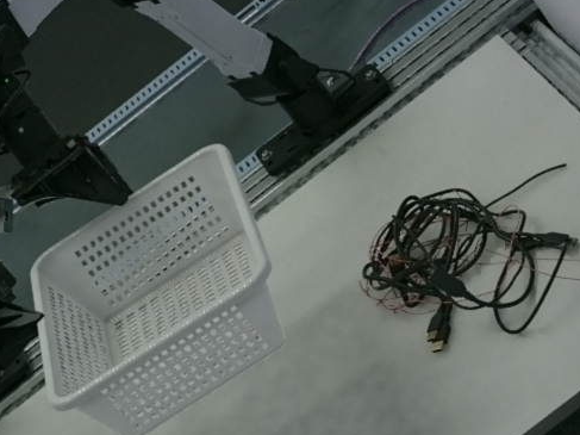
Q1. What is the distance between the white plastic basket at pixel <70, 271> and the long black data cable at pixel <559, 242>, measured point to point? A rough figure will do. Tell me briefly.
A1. Just about 57 cm.

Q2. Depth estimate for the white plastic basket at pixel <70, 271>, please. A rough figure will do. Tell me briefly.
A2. About 248 cm.

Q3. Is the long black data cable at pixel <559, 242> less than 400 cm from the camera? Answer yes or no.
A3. Yes

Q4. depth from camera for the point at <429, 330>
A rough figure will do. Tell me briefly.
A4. About 237 cm.

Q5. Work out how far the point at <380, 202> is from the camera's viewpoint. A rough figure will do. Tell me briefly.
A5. 265 cm, roughly.

